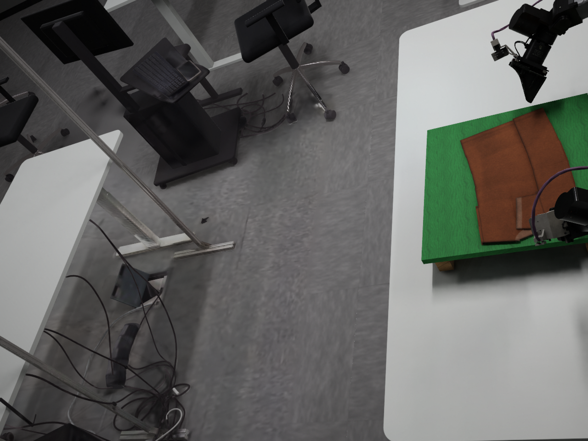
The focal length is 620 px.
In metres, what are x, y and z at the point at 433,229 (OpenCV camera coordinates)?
(0.380, 0.026, 1.695)

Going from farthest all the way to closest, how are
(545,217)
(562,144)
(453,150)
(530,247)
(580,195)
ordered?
(453,150) → (562,144) → (530,247) → (545,217) → (580,195)

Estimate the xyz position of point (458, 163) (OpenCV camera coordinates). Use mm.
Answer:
(475, -165, 1792)

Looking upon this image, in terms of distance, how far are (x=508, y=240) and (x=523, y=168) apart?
235 mm

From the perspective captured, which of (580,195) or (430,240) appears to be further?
(430,240)

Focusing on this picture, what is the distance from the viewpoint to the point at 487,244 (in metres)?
1.59

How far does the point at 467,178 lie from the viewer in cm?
174.5

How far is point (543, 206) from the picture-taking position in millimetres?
1565

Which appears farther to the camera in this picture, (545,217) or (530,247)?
(530,247)

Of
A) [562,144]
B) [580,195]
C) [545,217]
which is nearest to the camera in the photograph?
[580,195]

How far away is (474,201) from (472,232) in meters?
0.10

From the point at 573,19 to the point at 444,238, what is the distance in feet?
2.13

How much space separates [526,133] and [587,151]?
0.579 ft

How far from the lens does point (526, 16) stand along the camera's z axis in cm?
163.3

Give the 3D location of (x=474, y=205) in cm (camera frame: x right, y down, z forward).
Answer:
(48.7, -4.0, 167.8)

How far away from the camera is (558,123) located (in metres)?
1.71

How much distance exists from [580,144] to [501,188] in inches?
8.98

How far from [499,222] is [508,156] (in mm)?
225

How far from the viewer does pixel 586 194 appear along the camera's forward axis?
123.9 centimetres

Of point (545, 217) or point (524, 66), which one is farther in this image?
point (524, 66)

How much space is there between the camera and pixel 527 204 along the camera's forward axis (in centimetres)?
158.9

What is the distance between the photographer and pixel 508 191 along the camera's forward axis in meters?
1.64

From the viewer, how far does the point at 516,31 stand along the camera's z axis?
5.481 feet
